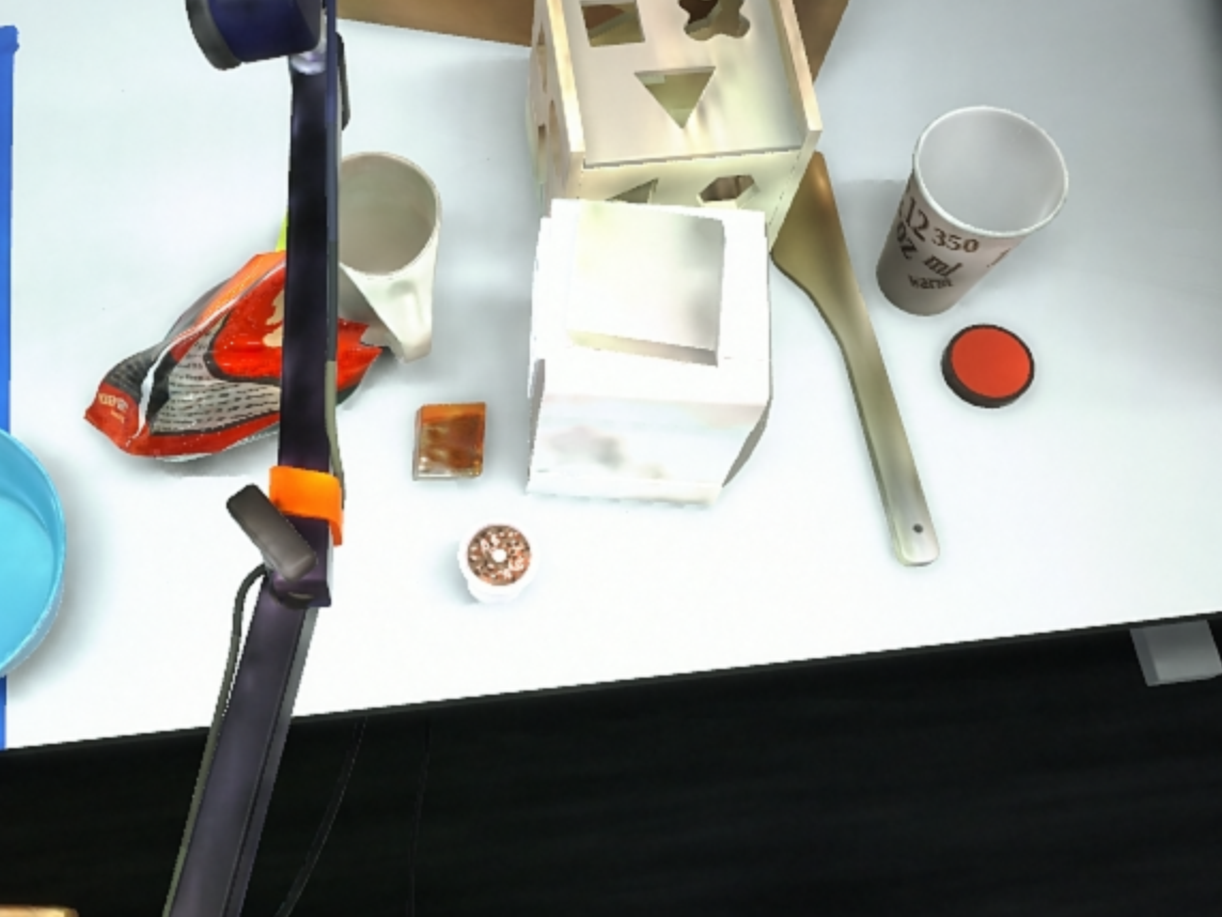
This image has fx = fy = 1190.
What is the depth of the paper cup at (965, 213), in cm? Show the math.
True span ≈ 8.3 cm
Endpoints: (914, 154), (1003, 257)
Span in pixels = √((1003 - 914)² + (257 - 154)²) = 136 px
Distance from the camera = focal length · true span / span in pixels = 1190 · 8.3 / 136 = 72.6 cm
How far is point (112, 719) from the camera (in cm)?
69.2
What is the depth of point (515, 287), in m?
0.786
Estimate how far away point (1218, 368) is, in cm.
77.1
